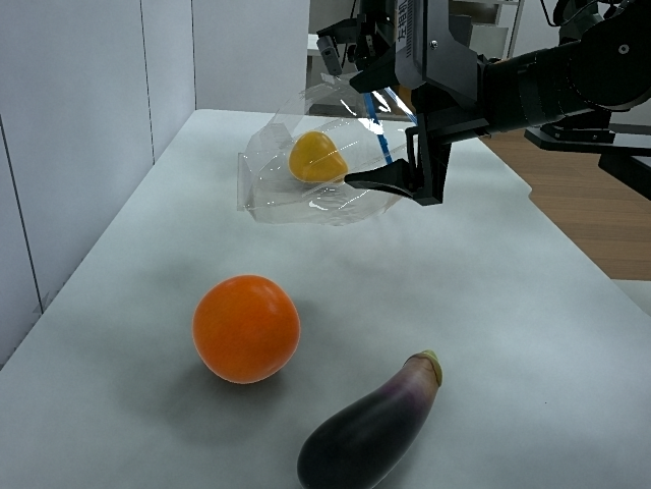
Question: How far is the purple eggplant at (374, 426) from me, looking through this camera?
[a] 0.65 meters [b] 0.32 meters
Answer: [b] 0.32 meters

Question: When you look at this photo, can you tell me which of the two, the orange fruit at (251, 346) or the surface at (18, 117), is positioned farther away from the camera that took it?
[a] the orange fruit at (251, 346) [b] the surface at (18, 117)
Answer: [b] the surface at (18, 117)

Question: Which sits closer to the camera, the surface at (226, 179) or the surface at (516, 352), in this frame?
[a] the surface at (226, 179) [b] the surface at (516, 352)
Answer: [b] the surface at (516, 352)

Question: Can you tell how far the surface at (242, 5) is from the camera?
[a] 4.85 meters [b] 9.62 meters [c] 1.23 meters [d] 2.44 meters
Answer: [c] 1.23 meters

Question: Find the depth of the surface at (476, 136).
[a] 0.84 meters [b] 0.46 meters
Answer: [b] 0.46 meters

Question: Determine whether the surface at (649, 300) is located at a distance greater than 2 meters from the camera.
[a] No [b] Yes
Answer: [a] No

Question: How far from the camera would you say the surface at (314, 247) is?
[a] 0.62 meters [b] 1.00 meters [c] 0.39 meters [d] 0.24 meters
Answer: [a] 0.62 meters

